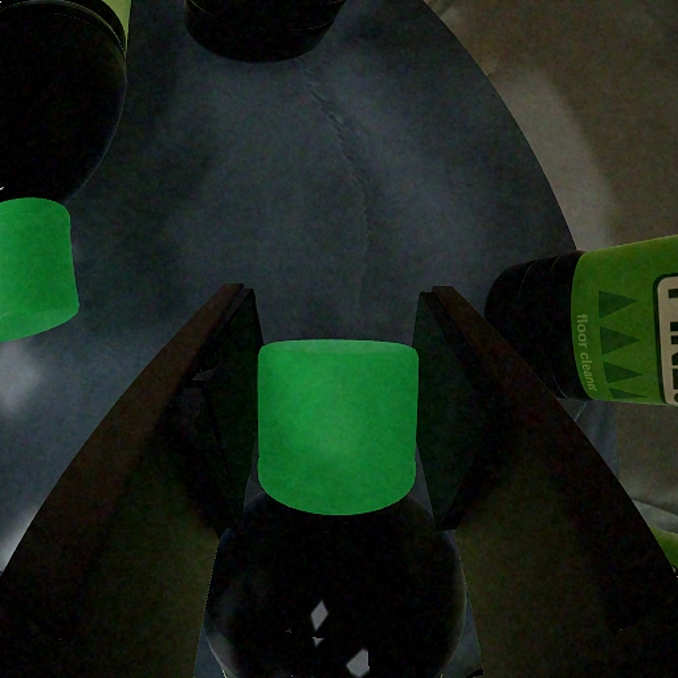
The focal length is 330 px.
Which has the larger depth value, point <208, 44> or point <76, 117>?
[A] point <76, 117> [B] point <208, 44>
B
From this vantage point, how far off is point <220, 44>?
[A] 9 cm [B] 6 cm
A
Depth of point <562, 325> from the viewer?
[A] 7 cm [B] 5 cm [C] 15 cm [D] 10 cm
D
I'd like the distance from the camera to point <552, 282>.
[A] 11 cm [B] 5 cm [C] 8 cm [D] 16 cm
A
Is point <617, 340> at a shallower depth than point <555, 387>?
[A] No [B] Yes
B
